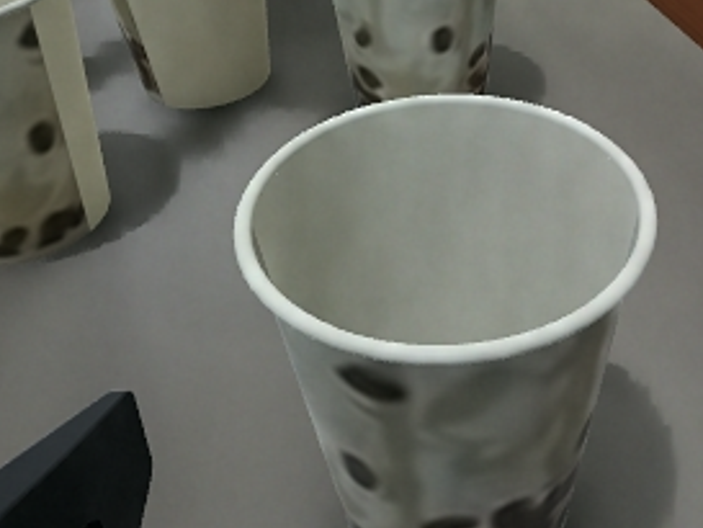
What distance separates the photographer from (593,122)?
12.97 inches

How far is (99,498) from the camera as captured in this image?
0.333 ft

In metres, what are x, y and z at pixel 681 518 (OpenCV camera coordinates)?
(0.080, 0.061, 0.199)

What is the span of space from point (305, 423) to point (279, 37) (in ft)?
0.785

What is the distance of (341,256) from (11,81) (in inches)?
4.92

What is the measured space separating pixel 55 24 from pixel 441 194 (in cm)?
14.0

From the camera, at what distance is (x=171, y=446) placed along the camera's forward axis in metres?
0.235

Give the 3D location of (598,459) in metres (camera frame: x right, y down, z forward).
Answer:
(0.065, 0.050, 0.214)

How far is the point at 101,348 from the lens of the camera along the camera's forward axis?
0.870 ft

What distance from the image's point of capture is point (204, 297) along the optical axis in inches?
10.89

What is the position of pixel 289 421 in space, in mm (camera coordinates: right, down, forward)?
(-15, 41, 236)

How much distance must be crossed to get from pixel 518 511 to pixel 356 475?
33 mm

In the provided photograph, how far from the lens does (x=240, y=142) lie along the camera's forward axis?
13.51 inches

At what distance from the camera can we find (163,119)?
1.190 ft

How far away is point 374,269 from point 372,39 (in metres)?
0.133

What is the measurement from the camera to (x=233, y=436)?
0.235m

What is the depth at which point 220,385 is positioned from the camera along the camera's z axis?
0.816ft

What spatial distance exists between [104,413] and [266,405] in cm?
14.0
